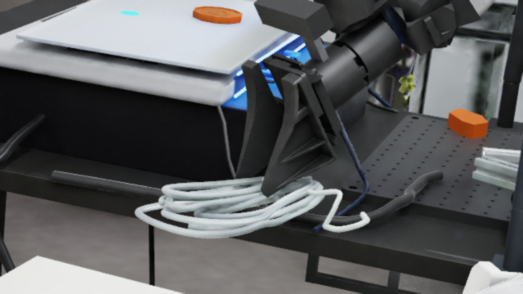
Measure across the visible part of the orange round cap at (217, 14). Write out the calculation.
True size ≈ 6.1 cm
Edges: (192, 13), (241, 16)
Size in the image = √((241 − 192)² + (16 − 13)²) = 49 px
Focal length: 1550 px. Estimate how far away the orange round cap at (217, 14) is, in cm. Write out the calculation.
Depth = focal length × true size ÷ size in the image = 1550 × 6.1 ÷ 49 = 193.0 cm
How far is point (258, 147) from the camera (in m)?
1.56
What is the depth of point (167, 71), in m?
1.74
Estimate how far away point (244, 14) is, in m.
2.00
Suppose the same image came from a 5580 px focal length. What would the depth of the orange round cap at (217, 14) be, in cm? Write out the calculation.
Depth = focal length × true size ÷ size in the image = 5580 × 6.1 ÷ 49 = 694.7 cm
